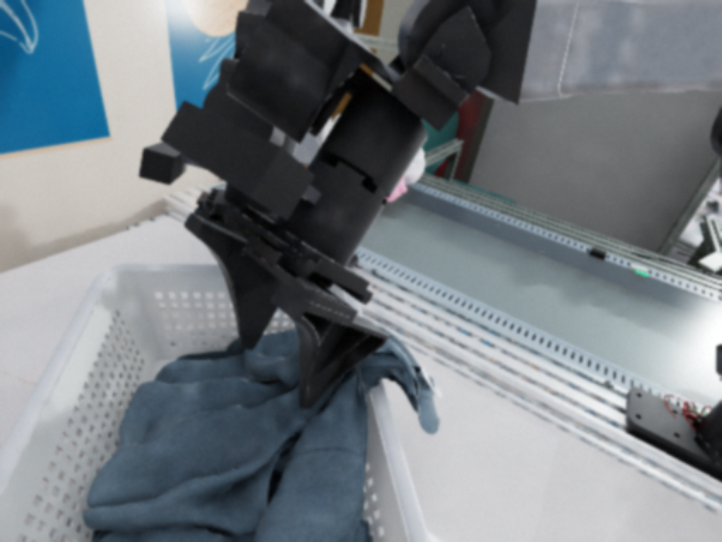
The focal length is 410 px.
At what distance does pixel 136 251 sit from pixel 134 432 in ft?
1.215

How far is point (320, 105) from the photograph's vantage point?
241 mm

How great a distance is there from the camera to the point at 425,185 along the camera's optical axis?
1.054 meters

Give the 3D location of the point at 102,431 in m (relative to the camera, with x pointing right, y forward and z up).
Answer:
(-0.212, 0.339, -0.131)

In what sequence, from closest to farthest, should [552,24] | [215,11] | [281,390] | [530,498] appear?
[552,24], [281,390], [530,498], [215,11]

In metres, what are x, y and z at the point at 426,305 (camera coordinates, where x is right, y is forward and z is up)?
(0.100, 0.630, -0.053)

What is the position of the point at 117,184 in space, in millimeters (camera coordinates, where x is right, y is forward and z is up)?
(-412, 700, 147)

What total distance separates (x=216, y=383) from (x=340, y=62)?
0.290 metres

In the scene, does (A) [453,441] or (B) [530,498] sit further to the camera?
(A) [453,441]

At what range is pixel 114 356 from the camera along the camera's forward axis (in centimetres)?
38.1

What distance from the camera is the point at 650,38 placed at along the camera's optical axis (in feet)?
0.733

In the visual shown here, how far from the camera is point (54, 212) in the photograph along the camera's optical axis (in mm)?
634

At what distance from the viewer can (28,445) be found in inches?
10.26

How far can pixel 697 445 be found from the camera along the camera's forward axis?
18.26 inches

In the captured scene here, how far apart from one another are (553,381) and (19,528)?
1.768ft

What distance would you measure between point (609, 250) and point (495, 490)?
2.294 ft

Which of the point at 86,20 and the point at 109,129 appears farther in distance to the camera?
the point at 109,129

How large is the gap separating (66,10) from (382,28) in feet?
3.497

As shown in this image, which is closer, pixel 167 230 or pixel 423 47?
pixel 423 47

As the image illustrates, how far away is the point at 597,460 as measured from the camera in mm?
444

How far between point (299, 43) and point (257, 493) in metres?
0.294

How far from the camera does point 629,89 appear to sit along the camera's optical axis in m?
0.240

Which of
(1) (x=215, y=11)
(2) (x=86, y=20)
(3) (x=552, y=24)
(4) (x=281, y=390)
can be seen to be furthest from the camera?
(1) (x=215, y=11)
